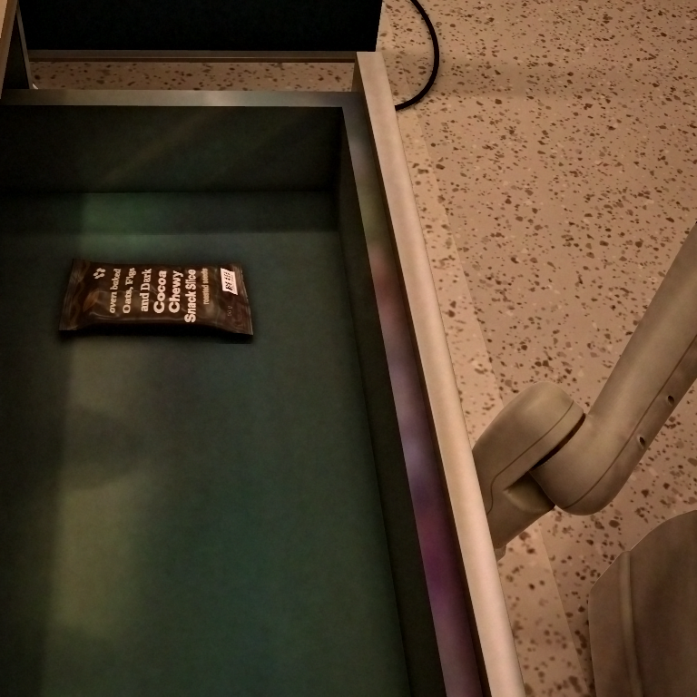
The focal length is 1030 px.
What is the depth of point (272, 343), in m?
0.711
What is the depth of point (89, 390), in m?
0.671
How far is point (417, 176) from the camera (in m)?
1.800
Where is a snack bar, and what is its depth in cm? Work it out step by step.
Position in the image: (96, 299)
Edge pixels: (64, 294), (247, 299)
Size in the image = sqrt((247 - 64)^2 + (299 - 294)^2) = 183 px
Real size: about 12.6 cm
Depth = focal length * real size / size in the image = 1030 * 12.6 / 183 = 70.9 cm
